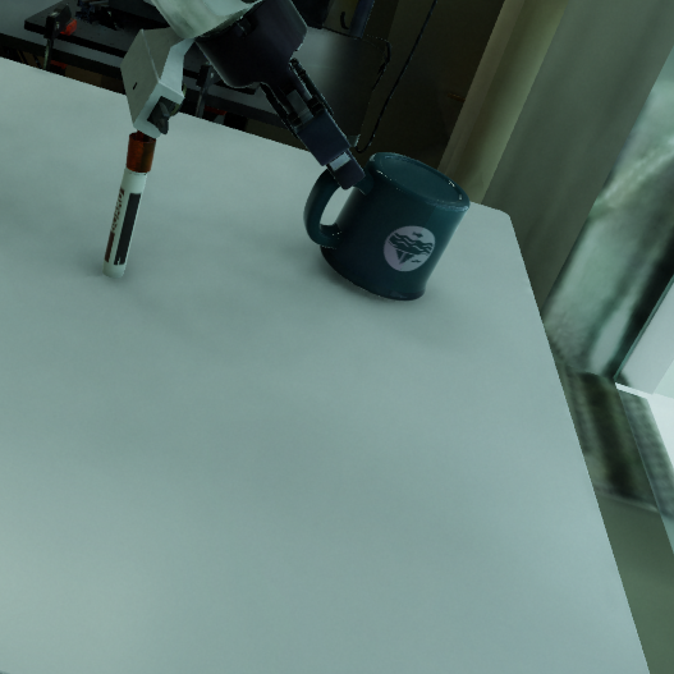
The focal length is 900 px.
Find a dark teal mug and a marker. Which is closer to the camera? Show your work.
Dark teal mug: at (367, 243), depth ≈ 76.3 cm
Marker: at (114, 251), depth ≈ 69.1 cm
Compare the depths: 69.1 < 76.3
Closer: marker
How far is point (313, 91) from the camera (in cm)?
69.5
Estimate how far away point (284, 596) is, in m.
0.47
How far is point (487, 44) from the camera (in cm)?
231.5
